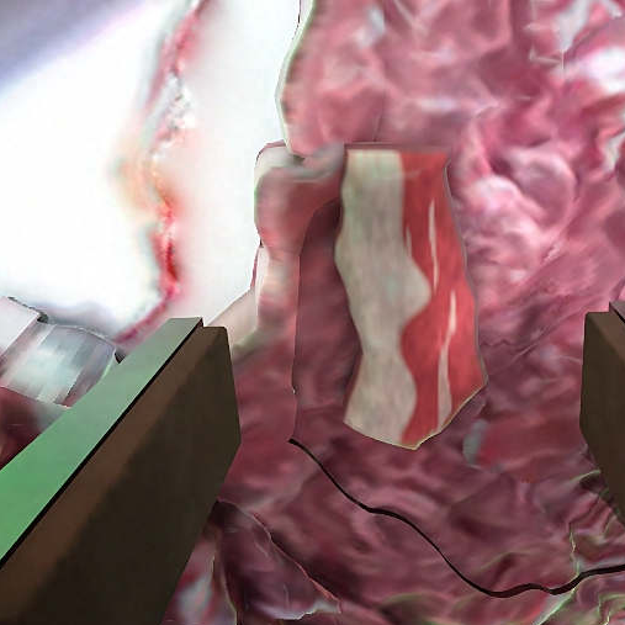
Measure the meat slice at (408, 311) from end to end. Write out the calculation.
Physical size ≈ 5.2 cm
Opposite edges: (400, 144), (416, 447)
Apparent size = √((416 - 400)² + (447 - 144)²) = 303 px
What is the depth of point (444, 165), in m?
0.109
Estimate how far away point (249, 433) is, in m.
0.134
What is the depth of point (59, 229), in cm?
14.1
